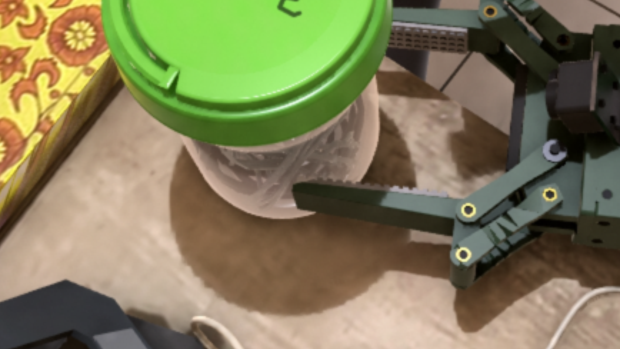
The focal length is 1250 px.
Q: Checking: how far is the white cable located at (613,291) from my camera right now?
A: 22.2 in
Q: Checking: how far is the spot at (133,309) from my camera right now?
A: 23.2 in
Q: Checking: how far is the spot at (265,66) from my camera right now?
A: 18.2 in
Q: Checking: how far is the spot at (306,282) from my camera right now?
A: 23.0 in
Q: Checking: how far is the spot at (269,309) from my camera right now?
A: 22.9 in
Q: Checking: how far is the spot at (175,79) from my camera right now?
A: 18.3 in
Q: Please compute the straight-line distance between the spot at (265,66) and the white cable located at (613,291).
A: 8.2 in
